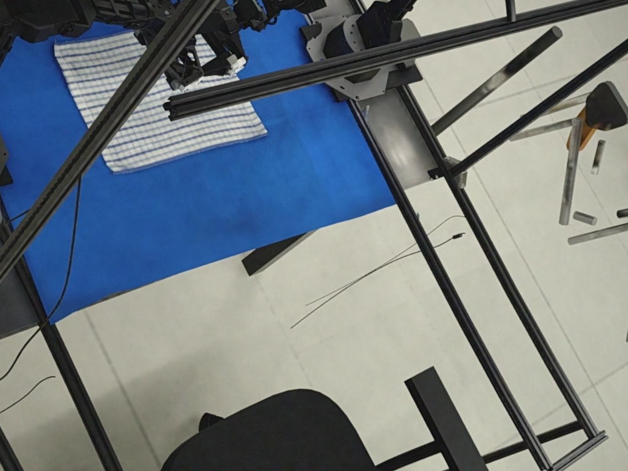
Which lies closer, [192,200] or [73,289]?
[73,289]

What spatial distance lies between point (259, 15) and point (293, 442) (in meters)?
0.875

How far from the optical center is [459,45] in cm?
140.2

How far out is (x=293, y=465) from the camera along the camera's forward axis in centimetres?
222.2

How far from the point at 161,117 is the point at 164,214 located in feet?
0.668

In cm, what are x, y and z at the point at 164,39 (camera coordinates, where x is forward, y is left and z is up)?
(103.5, 14.1, 18.5)

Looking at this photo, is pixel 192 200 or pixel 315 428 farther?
pixel 315 428

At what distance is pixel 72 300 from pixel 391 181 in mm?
778

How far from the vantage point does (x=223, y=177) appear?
2.095m

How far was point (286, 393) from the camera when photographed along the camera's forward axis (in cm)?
228.4

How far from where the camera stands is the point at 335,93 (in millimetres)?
2314

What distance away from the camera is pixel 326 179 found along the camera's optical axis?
223.3 cm

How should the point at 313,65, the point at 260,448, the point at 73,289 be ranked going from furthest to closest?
the point at 260,448, the point at 73,289, the point at 313,65

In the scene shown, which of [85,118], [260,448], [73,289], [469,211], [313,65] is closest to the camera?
[313,65]

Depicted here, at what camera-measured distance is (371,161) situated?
7.555 ft

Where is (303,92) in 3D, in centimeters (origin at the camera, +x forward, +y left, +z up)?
(229.7, 2.3, 30.1)

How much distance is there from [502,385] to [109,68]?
100.5 cm

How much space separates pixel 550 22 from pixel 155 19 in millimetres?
594

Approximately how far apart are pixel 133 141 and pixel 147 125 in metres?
0.051

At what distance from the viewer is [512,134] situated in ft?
7.407

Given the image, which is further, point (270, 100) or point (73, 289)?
point (270, 100)

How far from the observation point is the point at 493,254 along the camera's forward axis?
2382 mm

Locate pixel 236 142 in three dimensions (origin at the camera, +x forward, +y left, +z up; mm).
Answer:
(2142, 152, 182)
